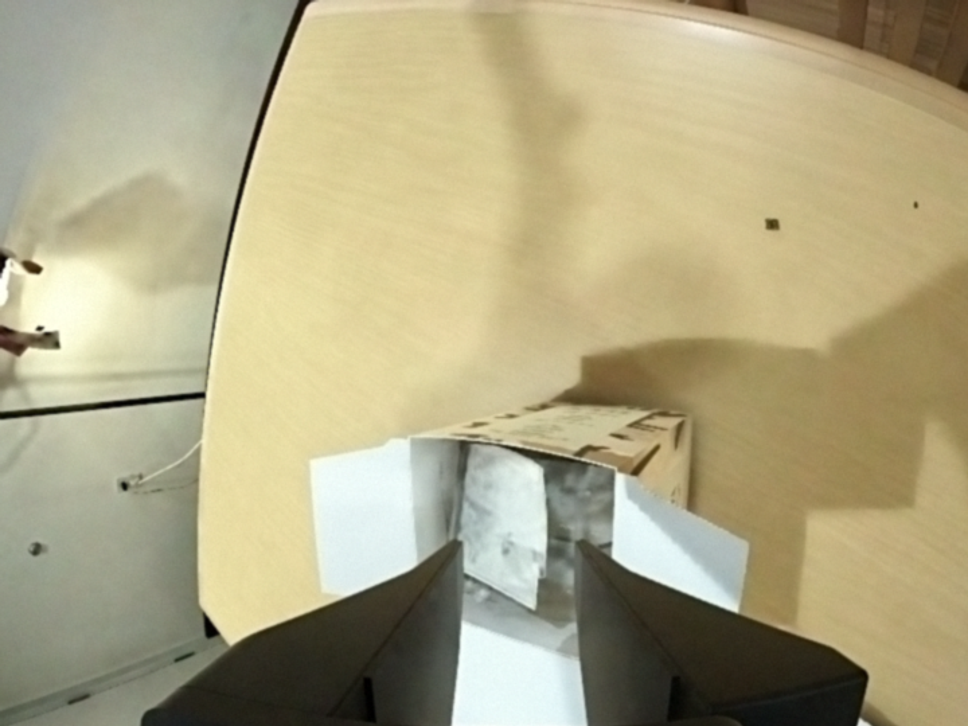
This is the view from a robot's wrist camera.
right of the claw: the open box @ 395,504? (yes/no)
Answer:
no
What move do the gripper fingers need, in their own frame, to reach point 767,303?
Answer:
right by 11.3 cm, then up by 8.6 cm, then forward by 9.0 cm
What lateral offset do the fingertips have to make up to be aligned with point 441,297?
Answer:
left by 4.5 cm
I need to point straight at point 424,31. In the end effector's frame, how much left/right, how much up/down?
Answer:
left by 6.4 cm, then up by 29.8 cm
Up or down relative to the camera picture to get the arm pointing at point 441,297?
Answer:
up
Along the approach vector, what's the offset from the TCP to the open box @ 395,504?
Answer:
approx. 7.0 cm
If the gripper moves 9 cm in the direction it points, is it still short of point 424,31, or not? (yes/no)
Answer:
yes
